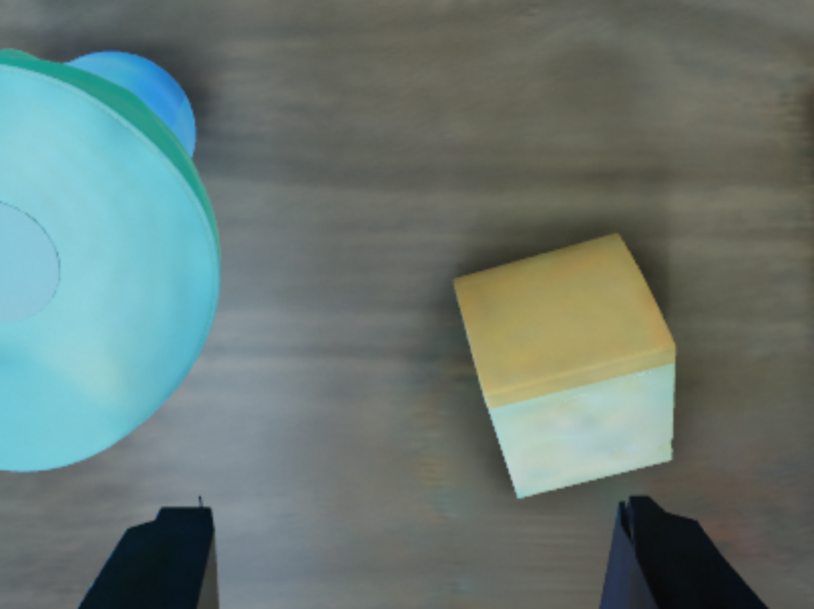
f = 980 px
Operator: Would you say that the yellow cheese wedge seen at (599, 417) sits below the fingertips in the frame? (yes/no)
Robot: No
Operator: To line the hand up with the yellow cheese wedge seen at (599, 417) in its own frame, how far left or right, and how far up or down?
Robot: 1.6 inches right, 0.5 inches down
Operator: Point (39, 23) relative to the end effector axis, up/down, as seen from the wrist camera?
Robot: 2.5 inches up
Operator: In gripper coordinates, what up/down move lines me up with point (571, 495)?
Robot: 1.9 inches down
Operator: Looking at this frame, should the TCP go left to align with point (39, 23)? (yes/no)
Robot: Yes
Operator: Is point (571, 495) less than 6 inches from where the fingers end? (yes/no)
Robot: Yes
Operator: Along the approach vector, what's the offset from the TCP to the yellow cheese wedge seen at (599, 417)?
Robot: Roughly 2.4 inches
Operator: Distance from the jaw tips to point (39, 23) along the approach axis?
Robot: Roughly 3.3 inches
